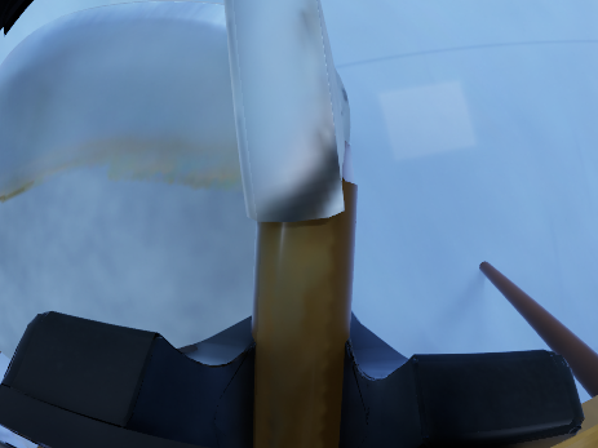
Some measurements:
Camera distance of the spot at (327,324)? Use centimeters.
around 8.6 cm

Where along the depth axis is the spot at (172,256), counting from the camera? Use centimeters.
around 30.3 cm

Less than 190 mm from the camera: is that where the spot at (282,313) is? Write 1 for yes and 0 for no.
1

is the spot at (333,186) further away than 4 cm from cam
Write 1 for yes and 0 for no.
1

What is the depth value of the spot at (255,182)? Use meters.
around 0.080 m

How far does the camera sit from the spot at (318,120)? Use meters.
around 0.076 m

